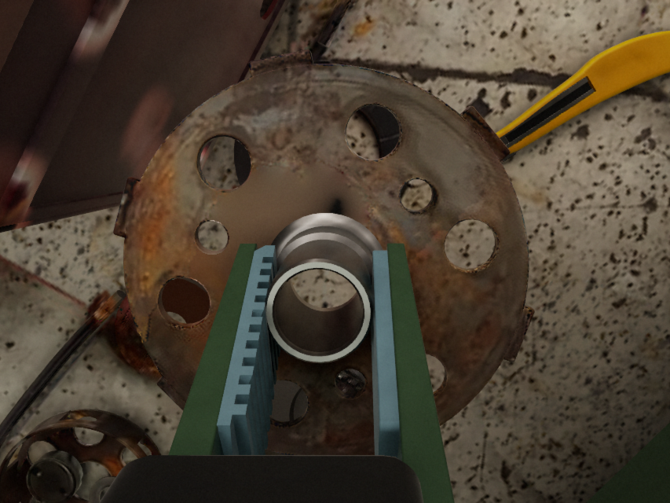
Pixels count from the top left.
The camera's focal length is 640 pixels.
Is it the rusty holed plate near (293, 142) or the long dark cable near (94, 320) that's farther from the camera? long dark cable
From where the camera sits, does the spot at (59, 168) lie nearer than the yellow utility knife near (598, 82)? Yes.
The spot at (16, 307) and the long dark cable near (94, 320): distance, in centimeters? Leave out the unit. 5.4
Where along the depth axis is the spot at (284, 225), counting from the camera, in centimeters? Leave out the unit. 14.6
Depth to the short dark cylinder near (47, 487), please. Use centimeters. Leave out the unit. 42.0
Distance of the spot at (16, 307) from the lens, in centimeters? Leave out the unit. 41.6
